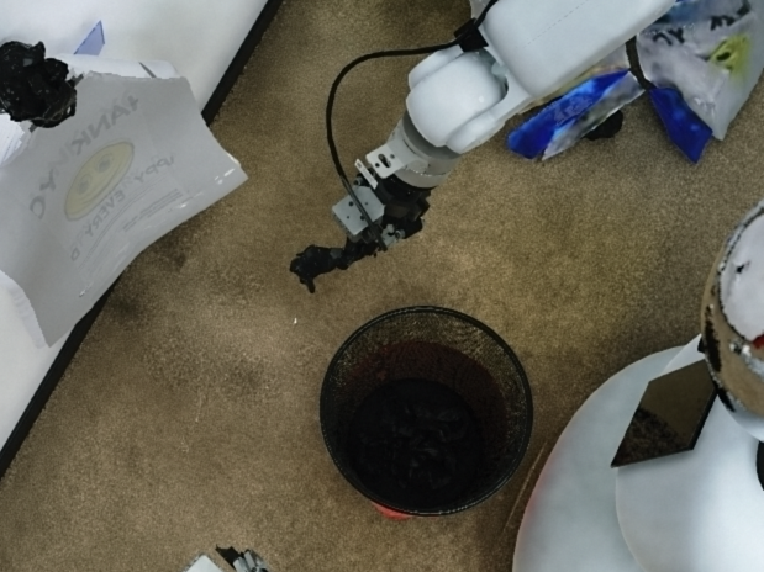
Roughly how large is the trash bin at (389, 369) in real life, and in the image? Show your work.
Physical span ≈ 23.6 cm
Opposite edges: (378, 315), (473, 506)
Apparent span = sqrt((473 - 378)^2 + (506 - 315)^2) = 213 px
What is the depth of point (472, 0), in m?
1.711
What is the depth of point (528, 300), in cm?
168.1
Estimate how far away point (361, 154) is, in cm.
175.1
